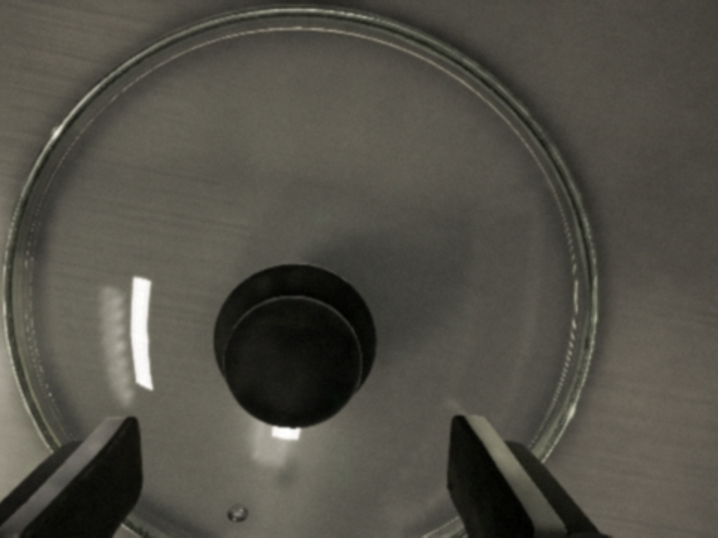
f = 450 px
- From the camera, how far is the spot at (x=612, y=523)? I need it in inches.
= 8.7
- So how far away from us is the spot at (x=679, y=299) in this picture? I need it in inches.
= 8.1
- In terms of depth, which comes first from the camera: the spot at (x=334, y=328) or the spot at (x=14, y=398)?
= spot at (x=334, y=328)
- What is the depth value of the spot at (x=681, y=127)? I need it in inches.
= 7.6
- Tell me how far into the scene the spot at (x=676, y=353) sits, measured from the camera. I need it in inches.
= 8.3
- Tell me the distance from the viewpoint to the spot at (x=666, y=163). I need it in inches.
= 7.7
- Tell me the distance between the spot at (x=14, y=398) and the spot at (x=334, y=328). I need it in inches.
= 6.3
